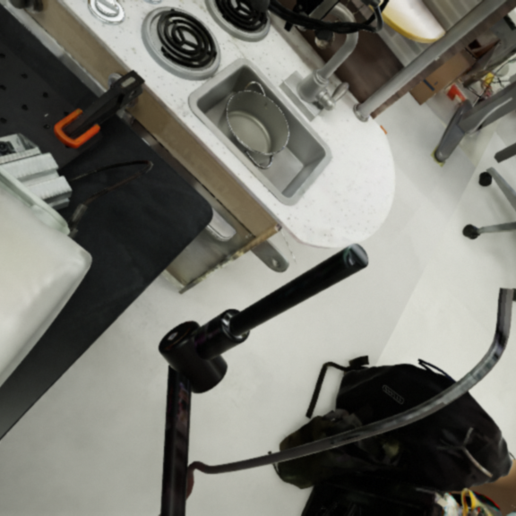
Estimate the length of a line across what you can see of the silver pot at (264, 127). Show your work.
True span ~ 13.1 cm
Edges: (230, 96), (281, 150)
Span in pixels = sqrt((281 - 230)**2 + (150 - 96)**2) = 74 px
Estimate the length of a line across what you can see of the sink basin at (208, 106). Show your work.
True span ~ 25.3 cm
Edges: (213, 77), (312, 182)
Span in pixels = sqrt((312 - 213)**2 + (182 - 77)**2) = 144 px
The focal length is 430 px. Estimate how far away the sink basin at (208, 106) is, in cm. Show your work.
Distance = focal length * true span / span in pixels = 430 * 25.3 / 144 = 75.5 cm
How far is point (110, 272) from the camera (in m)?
0.433
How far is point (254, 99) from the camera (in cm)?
81.2
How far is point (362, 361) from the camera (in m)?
1.434
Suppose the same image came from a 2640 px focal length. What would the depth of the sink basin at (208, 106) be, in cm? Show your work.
Distance = focal length * true span / span in pixels = 2640 * 25.3 / 144 = 463.8 cm
